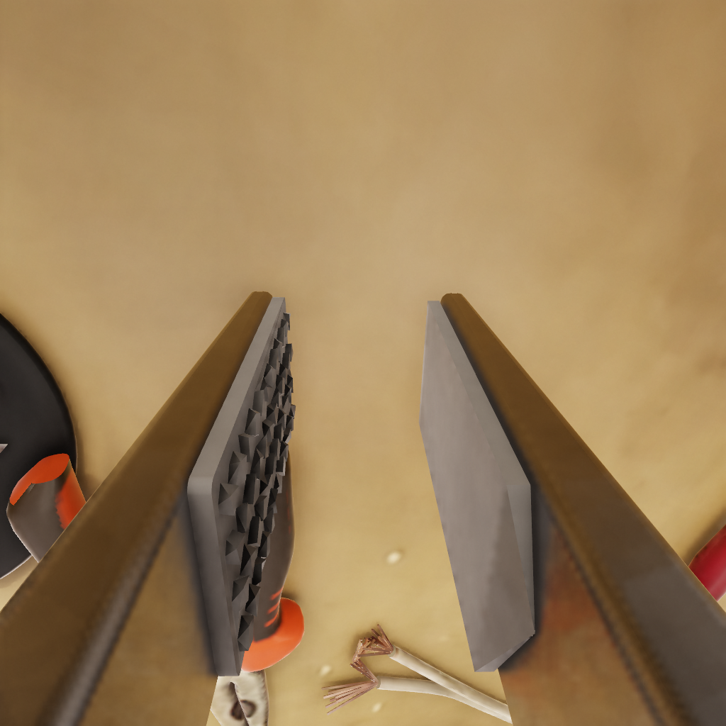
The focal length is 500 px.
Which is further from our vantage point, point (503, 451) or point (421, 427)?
point (421, 427)

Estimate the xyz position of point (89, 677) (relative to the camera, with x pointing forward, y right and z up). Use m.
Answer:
(0.026, -0.014, -0.016)

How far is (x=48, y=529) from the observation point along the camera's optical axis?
11.4 cm

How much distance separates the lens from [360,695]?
19.7 cm

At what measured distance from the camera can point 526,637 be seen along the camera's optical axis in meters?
0.042

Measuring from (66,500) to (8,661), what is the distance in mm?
104

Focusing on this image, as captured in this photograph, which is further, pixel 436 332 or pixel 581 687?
pixel 436 332

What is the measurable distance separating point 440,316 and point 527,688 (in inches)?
1.95

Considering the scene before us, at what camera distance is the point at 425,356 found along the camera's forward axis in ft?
0.286

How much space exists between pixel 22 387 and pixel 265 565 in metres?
0.074

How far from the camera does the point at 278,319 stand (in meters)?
0.078

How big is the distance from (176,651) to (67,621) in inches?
0.50

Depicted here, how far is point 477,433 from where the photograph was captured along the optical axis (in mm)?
51

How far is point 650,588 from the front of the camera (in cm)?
3.1

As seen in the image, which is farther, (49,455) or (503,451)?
(49,455)

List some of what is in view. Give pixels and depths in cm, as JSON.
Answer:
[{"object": "white wire", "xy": [493, 709], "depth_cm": 22.4}]

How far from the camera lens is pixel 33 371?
0.113 meters

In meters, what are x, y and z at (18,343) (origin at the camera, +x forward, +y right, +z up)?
(0.110, -0.076, 0.004)
